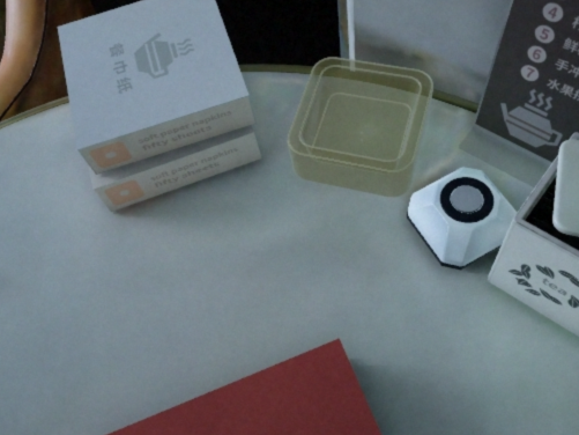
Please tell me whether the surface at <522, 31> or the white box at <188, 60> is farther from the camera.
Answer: The white box at <188, 60>
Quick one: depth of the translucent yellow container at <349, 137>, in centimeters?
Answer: 44.6 centimetres
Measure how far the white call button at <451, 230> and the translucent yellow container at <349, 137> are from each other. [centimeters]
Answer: 10.8 centimetres
